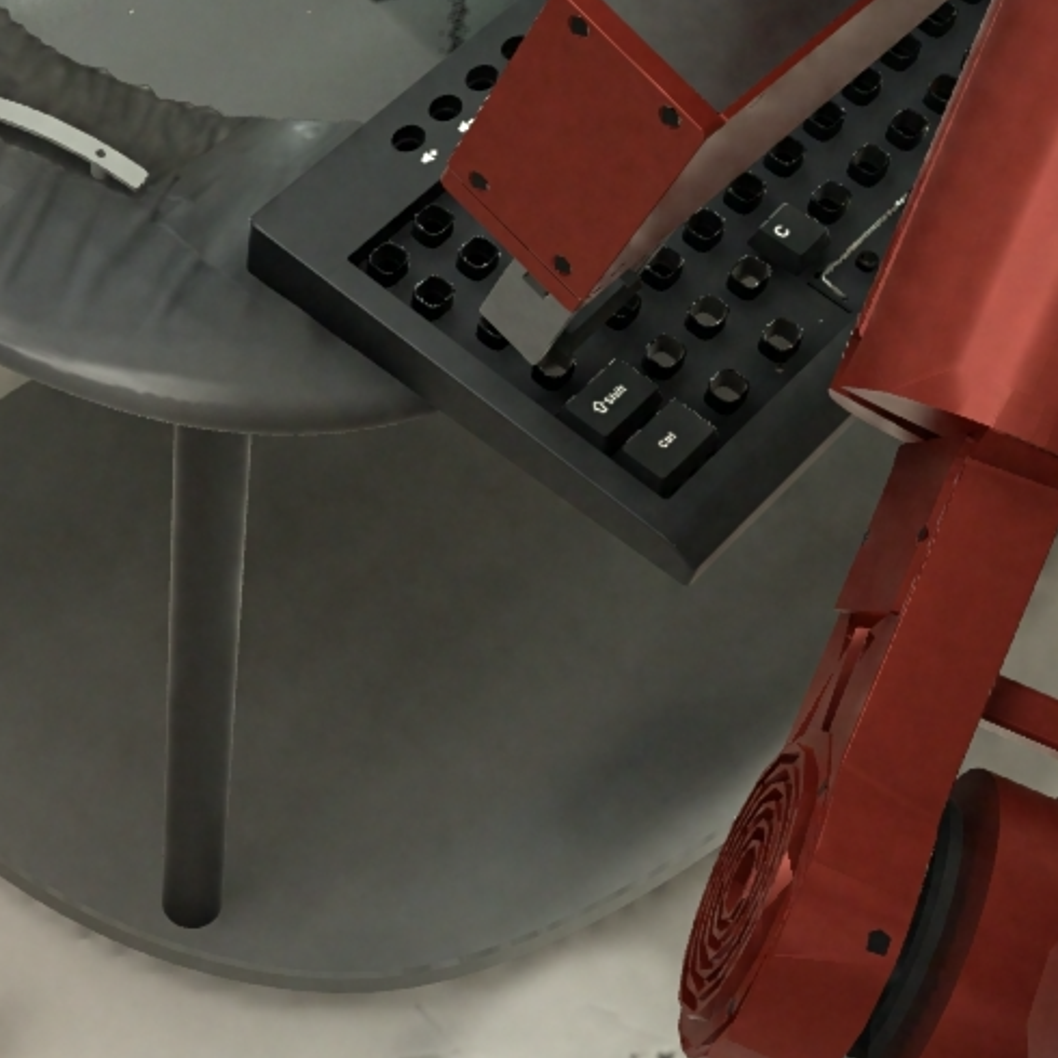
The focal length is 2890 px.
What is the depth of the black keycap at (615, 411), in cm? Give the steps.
True size ≈ 1.7 cm
Endpoints: (588, 384), (633, 429)
Apparent size = √((633 - 588)² + (429 - 384)²) = 64 px
Depth = focal length · true size / apparent size = 2890 · 1.7 / 64 = 76.8 cm
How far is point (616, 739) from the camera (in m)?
1.196
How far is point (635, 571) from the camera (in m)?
1.247
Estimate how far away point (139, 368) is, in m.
0.788
